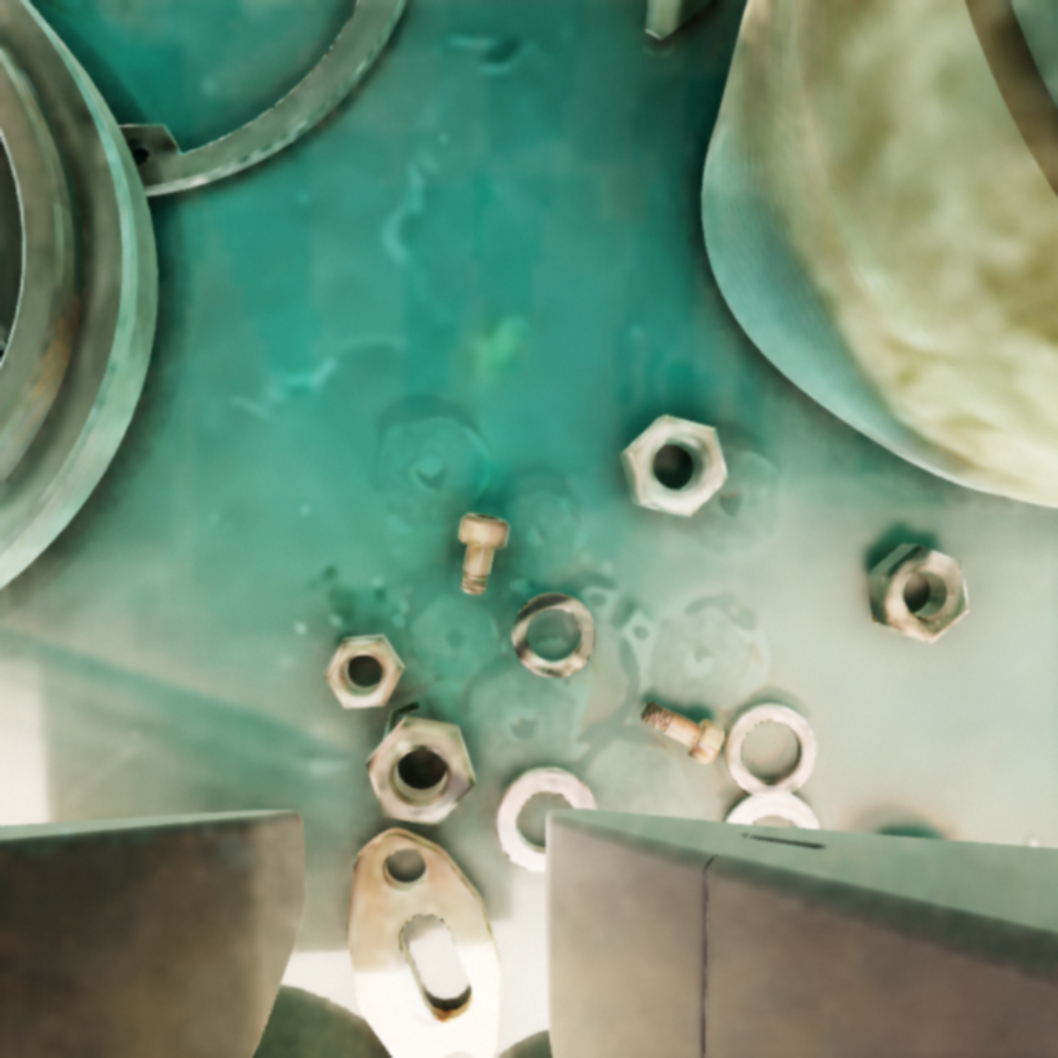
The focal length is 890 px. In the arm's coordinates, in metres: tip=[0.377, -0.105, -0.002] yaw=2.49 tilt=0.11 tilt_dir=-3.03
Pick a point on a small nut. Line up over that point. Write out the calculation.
Small nut: at (393, 672)
Where the gripper would land: (434, 754)
Error right in the image ≈ -0.004 m
Error up in the image ≈ 0.012 m
Image right, in the arm's axes = (cos(yaw), sin(yaw)) = (cos(2.49), sin(2.49)) = (-0.795, 0.606)
Image up, in the arm's axes = (-sin(yaw), cos(yaw)) = (-0.606, -0.795)
Move = error right · image right + error up · image up = -0.004 · (-0.795, 0.606) + 0.012 · (-0.606, -0.795) = (-0.004, -0.012) m
Target = tip + move = (0.377, -0.105) + (-0.004, -0.012) = (0.373, -0.117) m
Distance to move = √((-0.004)² + (-0.012)²) = 0.013 m
Lined up before the move (within 0.02 m)? 0.013 < 0.02, so yes
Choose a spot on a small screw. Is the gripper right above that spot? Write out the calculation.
Small screw: at (475, 575)
Where the gripper would land: (434, 754)
Error right in the image ≈ 0.006 m
Error up in the image ≈ 0.025 m
Image right, in the arm's axes = (cos(yaw), sin(yaw)) = (cos(2.49), sin(2.49)) = (-0.795, 0.606)
Image up, in the arm's axes = (-sin(yaw), cos(yaw)) = (-0.606, -0.795)
Move = error right · image right + error up · image up = 0.006 · (-0.795, 0.606) + 0.025 · (-0.606, -0.795) = (-0.020, -0.016) m
Target = tip + move = (0.377, -0.105) + (-0.020, -0.016) = (0.357, -0.121) m
Distance to move = √((-0.020)² + (-0.016)²) = 0.026 m
Lined up (within 0.02 m)? 0.026 ≥ 0.02, so no
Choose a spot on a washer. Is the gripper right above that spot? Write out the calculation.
Washer: at (533, 853)
Where the gripper would land: (434, 754)
Error right in the image ≈ 0.013 m
Error up in the image ≈ -0.012 m
Image right, in the arm's axes = (cos(yaw), sin(yaw)) = (cos(2.49), sin(2.49)) = (-0.795, 0.606)
Image up, in the arm's axes = (-sin(yaw), cos(yaw)) = (-0.606, -0.795)
Move = error right · image right + error up · image up = 0.013 · (-0.795, 0.606) + (-0.012) · (-0.606, -0.795) = (-0.003, 0.017) m
Target = tip + move = (0.377, -0.105) + (-0.003, 0.017) = (0.374, -0.088) m
Distance to move = √((-0.003)² + 0.017²) = 0.017 m
Lined up (within 0.02 m)? 0.017 < 0.02, so yes
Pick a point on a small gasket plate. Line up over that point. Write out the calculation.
Small gasket plate: at (422, 1028)
Where the gripper would land: (434, 754)
Error right in the image ≈ -0.001 m
Error up in the image ≈ -0.035 m
Image right, in the arm's axes = (cos(yaw), sin(yaw)) = (cos(2.49), sin(2.49)) = (-0.795, 0.606)
Image up, in the arm's axes = (-sin(yaw), cos(yaw)) = (-0.606, -0.795)
Move = error right · image right + error up · image up = -0.001 · (-0.795, 0.606) + (-0.035) · (-0.606, -0.795) = (0.022, 0.027) m
Target = tip + move = (0.377, -0.105) + (0.022, 0.027) = (0.399, -0.078) m
Distance to move = √(0.022² + 0.027²) = 0.035 m
Lined up before the move (within 0.02 m)? 0.035 ≥ 0.02, so no
